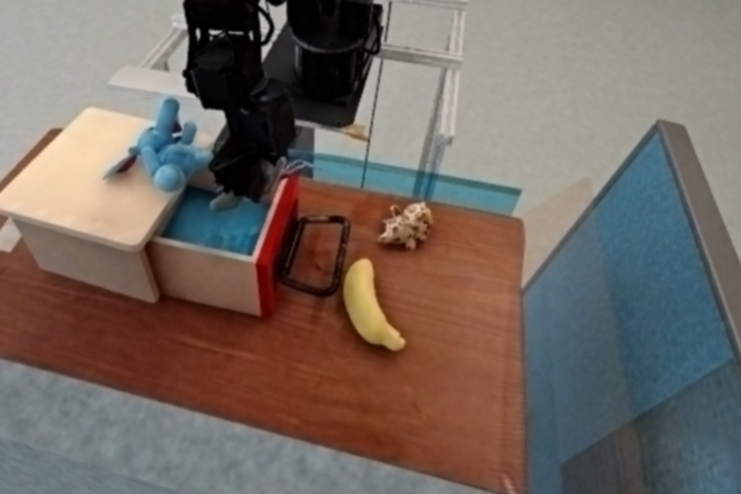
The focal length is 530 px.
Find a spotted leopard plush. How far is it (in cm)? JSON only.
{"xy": [410, 227], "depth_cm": 55.8}
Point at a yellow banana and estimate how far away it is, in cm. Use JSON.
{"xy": [363, 302], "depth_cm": 48.4}
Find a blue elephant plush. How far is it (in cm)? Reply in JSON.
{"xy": [168, 155], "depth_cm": 46.8}
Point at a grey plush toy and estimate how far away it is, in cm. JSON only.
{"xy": [273, 171], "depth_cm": 44.3}
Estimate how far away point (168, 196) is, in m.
0.475
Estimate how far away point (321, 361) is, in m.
0.475
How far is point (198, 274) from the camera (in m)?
0.480
